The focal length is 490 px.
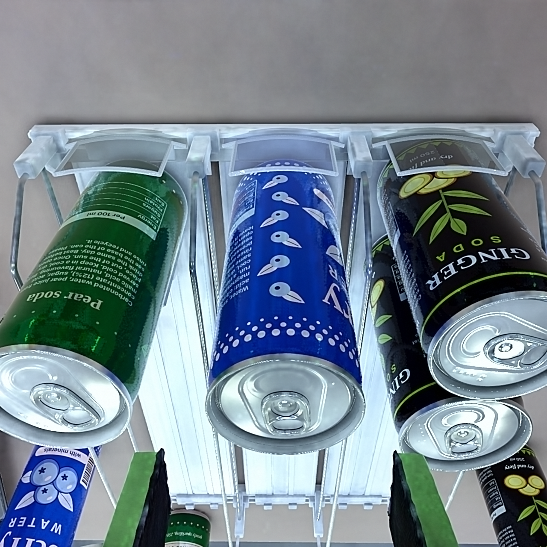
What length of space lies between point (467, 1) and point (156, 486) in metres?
0.221

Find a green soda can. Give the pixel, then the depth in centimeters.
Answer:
(91,293), 16.6 centimeters

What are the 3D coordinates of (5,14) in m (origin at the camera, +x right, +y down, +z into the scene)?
(-0.118, -0.114, 0.215)

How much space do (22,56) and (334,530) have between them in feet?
1.728

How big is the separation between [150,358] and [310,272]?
206 millimetres

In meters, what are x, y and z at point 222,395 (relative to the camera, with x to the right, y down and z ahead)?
(-0.017, 0.040, 0.159)

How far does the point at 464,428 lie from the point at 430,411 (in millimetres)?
23

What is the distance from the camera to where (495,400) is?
7.06 inches

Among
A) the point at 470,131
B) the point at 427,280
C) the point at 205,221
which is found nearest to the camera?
the point at 427,280

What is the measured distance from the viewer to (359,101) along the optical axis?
238 millimetres

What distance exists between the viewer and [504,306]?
15.3cm

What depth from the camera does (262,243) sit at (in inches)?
7.39

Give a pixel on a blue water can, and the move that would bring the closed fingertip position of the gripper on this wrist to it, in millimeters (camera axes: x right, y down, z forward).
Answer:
(290, 245), offset (5, -65, 45)

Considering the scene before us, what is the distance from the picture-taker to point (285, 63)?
8.94 inches

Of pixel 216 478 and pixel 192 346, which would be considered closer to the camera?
pixel 192 346

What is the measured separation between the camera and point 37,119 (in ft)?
0.805

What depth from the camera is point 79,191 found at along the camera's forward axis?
271 mm

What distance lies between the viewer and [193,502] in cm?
47.2

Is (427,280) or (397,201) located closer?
(427,280)
